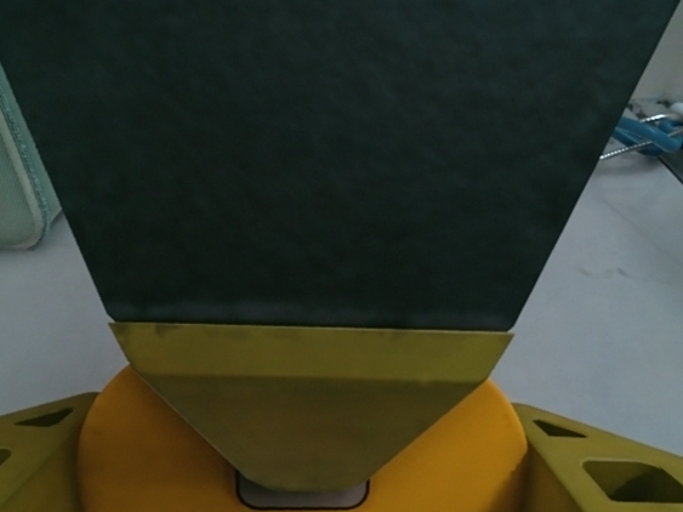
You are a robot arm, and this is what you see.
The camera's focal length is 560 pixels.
Query: From the camera's point of view, how much farther is point [666, 194] than point [339, 510]? Tell me briefly.
Result: Taking point [339, 510] as the reference, point [666, 194] is farther away by 29.4 centimeters.
Query: Is distance camera to point [678, 277] smaller than 47 centimeters? Yes or no?
Result: Yes
Query: i need the depth for point [681, 373]
Tell me briefly.
Result: The camera is separated from point [681, 373] by 24.7 centimeters.
Query: How far is point [392, 453] from me, looking through this camera? Tell me briefly.
Result: From the viewpoint of this photo, point [392, 453] is 6.4 centimeters away.
